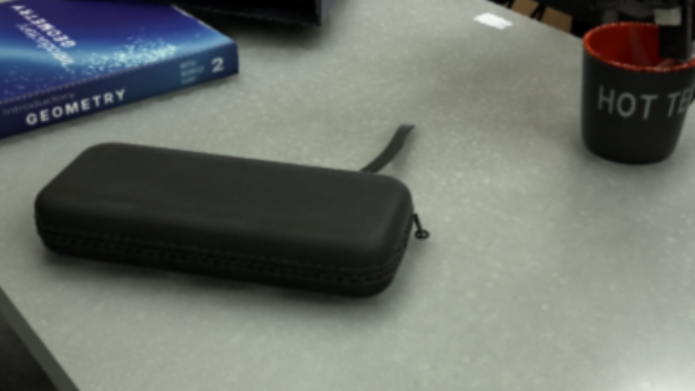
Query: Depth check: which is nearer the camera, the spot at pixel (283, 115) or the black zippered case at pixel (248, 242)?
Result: black zippered case at pixel (248, 242)
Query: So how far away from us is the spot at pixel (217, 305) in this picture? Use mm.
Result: 619
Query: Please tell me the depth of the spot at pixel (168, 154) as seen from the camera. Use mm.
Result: 691
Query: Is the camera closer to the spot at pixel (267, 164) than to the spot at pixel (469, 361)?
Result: No.
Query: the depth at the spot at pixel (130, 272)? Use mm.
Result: 649
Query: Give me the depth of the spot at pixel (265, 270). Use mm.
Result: 615
